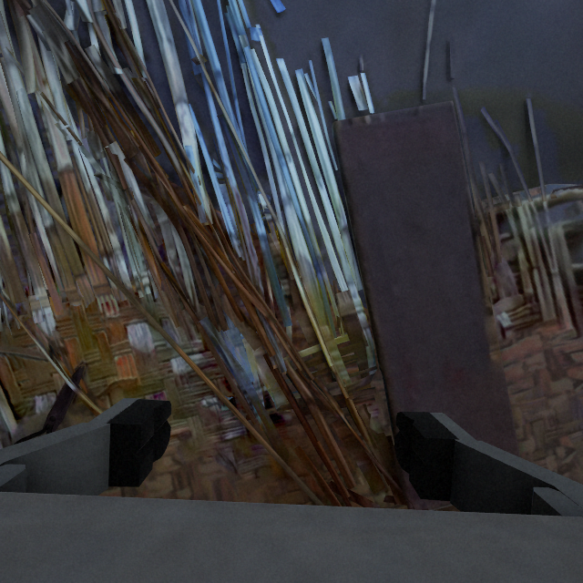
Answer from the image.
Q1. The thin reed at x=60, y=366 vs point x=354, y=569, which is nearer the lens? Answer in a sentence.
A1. Point x=354, y=569 is closest.

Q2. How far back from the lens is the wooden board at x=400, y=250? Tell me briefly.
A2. About 0.340 metres from the camera.

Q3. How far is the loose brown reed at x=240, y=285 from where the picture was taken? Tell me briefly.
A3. Roughly 0.314 metres from the viewpoint.

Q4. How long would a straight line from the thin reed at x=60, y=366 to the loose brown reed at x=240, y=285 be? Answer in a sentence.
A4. They're about 0.293 metres apart.

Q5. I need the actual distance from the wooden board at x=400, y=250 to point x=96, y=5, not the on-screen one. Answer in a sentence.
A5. It comes to 0.547 metres.

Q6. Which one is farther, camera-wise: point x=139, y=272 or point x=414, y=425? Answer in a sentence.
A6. That would be point x=139, y=272.

